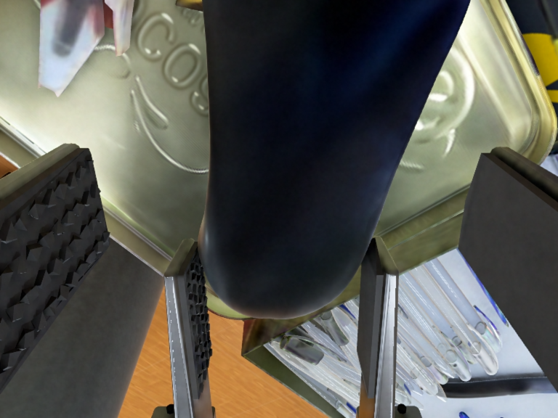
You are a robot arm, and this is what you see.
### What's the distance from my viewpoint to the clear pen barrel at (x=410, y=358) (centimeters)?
27.2 centimeters

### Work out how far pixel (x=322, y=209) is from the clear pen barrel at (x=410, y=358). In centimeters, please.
21.3 centimeters

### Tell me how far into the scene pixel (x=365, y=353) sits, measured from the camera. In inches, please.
5.6 inches

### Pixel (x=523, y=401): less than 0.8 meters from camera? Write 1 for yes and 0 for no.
1

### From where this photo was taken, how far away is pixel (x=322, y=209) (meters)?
0.101 meters

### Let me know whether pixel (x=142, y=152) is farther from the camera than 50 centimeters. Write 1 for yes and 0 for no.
0

